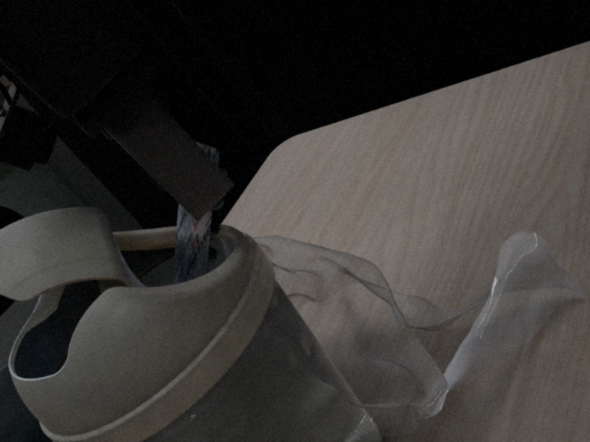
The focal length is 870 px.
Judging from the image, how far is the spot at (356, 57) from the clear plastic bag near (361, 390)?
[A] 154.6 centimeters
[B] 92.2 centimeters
[A] 154.6 centimeters
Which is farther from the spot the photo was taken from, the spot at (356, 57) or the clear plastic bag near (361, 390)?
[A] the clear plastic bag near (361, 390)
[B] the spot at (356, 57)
[B] the spot at (356, 57)
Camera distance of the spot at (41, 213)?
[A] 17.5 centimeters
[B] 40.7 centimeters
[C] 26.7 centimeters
[B] 40.7 centimeters
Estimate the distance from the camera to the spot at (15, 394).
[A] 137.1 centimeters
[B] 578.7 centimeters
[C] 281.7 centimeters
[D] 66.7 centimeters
[A] 137.1 centimeters
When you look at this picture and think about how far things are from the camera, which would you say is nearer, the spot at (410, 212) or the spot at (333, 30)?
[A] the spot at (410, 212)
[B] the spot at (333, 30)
[A] the spot at (410, 212)
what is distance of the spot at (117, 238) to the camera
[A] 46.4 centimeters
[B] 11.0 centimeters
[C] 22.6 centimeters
[A] 46.4 centimeters
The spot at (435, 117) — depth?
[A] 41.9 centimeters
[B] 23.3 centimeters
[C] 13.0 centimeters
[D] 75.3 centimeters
[D] 75.3 centimeters
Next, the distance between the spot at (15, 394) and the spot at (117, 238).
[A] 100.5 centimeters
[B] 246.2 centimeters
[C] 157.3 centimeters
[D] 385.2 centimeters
[A] 100.5 centimeters
